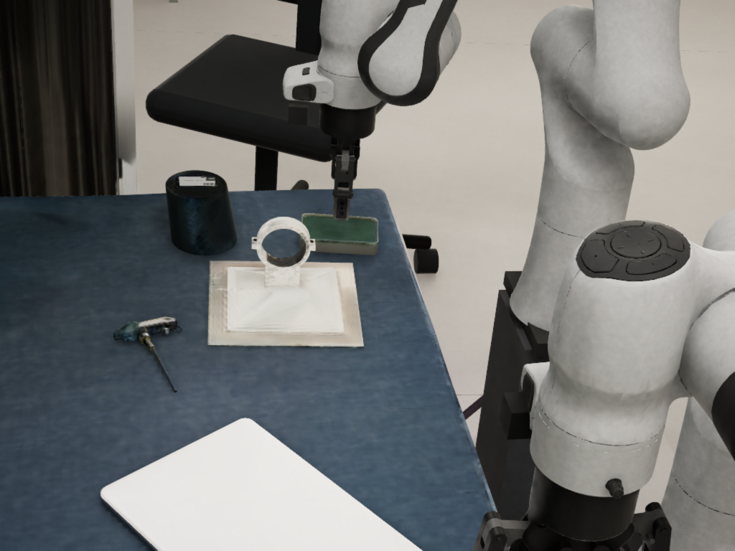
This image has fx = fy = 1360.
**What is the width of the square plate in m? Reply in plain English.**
The real-world width of the square plate is close to 0.19 metres.

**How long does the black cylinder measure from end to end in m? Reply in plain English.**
The physical length of the black cylinder comes to roughly 0.12 metres.

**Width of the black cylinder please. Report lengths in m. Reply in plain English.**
The black cylinder is roughly 0.09 metres across.

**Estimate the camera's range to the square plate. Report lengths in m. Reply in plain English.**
The square plate lies at roughly 1.73 metres from the camera.

